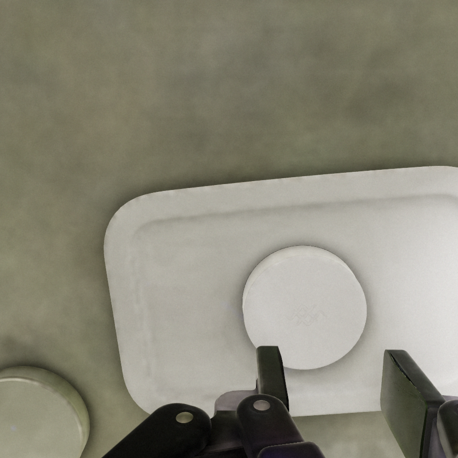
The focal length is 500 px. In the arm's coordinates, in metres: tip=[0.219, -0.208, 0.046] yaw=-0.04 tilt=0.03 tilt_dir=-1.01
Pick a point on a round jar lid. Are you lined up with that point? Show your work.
Round jar lid: at (43, 432)
Spot straight below the gripper: (311, 327)
Error right in the picture: about -0.126 m
Error up in the picture: about -0.072 m
Picture right, in the arm's axes = (cos(yaw), sin(yaw)) = (cos(-0.04), sin(-0.04)) = (0.999, -0.040)
Picture up, in the arm's axes = (-sin(yaw), cos(yaw)) = (0.040, 0.999)
Move = error right * picture right + error up * picture up = -0.126 * (0.999, -0.040) + (-0.072) * (0.040, 0.999) = (-0.129, -0.067) m
New position = tip + move = (0.219, -0.208) + (-0.129, -0.067) = (0.090, -0.275) m
Length of the move = sqrt((-0.129)^2 + (-0.067)^2) = 0.145 m
Lined up (within 0.02 m)? 0.145 >= 0.02, so no
